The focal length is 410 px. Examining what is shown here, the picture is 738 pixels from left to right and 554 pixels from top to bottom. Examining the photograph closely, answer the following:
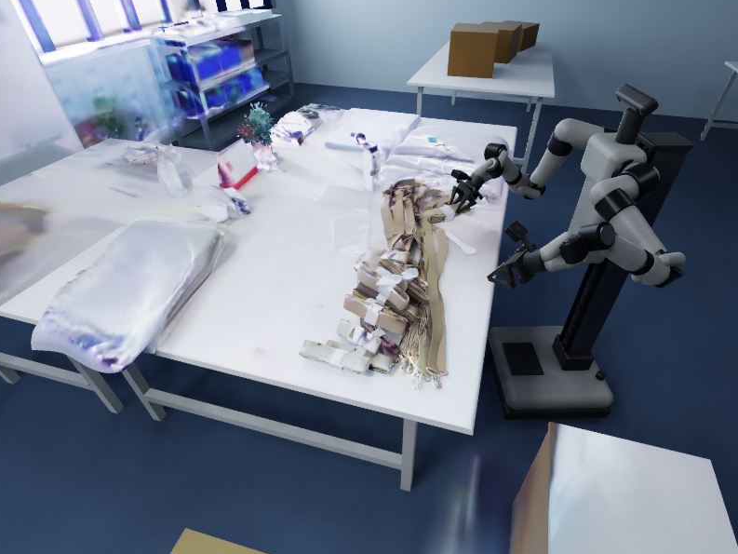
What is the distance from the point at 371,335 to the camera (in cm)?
113.2

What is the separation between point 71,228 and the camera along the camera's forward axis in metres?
1.743

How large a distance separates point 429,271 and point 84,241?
1341mm

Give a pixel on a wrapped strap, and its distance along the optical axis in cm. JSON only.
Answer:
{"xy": [382, 282], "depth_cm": 114.5}

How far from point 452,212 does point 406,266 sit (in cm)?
29.1

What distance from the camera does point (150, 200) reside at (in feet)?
6.311

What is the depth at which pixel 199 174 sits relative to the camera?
2138mm

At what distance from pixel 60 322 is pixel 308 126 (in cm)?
180.9

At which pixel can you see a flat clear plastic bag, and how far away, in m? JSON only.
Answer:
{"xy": [350, 236], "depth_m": 1.640}

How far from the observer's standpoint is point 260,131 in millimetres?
2198

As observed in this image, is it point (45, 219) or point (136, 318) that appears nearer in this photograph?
point (136, 318)

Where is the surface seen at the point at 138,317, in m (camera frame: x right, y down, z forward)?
(-0.643, 0.114, 1.180)

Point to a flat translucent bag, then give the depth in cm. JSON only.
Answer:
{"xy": [360, 200], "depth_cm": 187.7}

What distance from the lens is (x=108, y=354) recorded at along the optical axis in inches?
42.26

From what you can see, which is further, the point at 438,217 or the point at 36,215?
the point at 36,215

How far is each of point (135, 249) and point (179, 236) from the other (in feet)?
0.482

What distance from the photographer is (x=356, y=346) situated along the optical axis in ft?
3.722

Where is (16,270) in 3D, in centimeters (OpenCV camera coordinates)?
(-123.6, -2.0, 152.2)

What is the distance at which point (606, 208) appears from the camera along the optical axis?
111.5 cm

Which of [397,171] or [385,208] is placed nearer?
[385,208]
